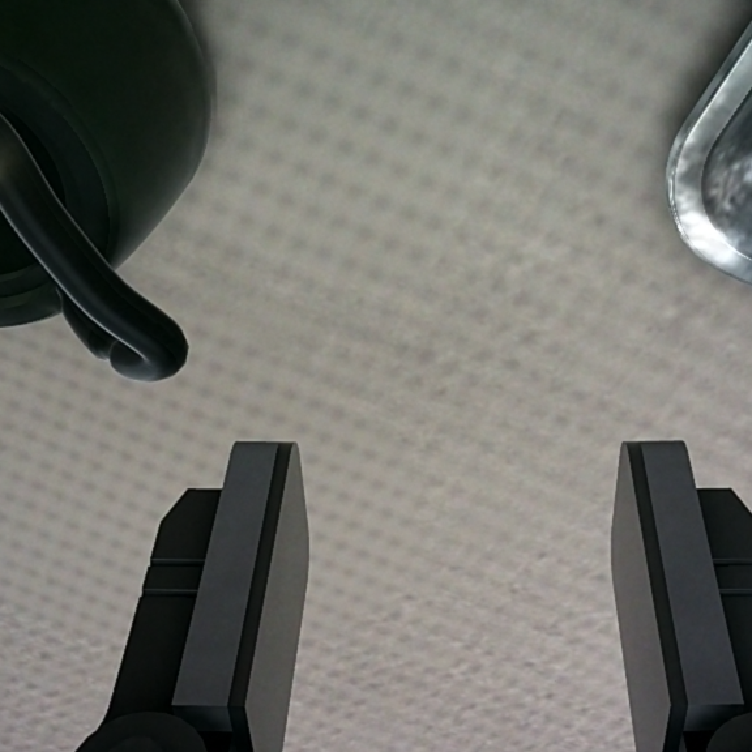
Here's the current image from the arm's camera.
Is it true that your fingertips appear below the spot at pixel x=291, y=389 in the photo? Yes.
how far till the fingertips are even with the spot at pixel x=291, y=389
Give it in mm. Approx. 194 mm.
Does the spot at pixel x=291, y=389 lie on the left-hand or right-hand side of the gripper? Left.
